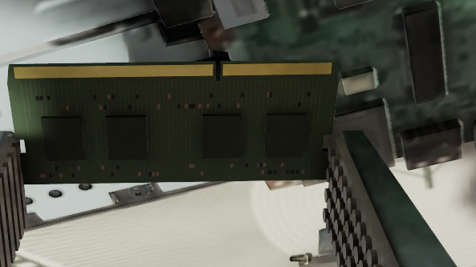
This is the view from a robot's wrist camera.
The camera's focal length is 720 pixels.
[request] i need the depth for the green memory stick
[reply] 149 millimetres.
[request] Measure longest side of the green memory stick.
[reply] 67 millimetres.
